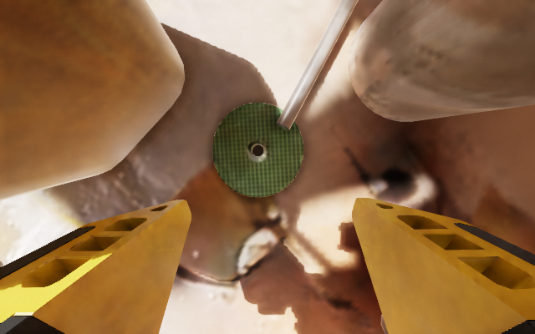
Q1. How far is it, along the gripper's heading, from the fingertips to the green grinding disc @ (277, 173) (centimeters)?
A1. 5.1 cm

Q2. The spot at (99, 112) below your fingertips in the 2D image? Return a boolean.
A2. false

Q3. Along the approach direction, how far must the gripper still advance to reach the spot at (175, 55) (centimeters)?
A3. 7.1 cm

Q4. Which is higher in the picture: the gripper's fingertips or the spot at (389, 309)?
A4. the gripper's fingertips

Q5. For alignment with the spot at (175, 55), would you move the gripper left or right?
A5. left

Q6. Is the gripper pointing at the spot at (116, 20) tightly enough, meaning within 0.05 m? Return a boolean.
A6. false

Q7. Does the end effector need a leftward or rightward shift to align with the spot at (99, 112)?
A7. left

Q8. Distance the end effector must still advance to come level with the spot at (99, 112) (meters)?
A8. 0.018 m

